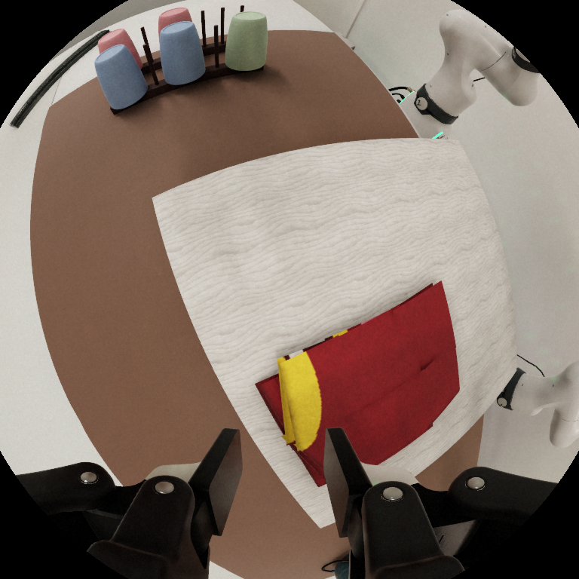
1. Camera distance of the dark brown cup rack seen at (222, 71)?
27.1 centimetres
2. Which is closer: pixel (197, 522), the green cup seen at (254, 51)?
pixel (197, 522)
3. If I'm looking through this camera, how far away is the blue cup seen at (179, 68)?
21.3 centimetres
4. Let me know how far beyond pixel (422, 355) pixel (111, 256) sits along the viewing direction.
5.8 centimetres
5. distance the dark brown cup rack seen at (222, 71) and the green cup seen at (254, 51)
7.7 centimetres
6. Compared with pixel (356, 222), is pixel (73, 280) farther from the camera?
yes
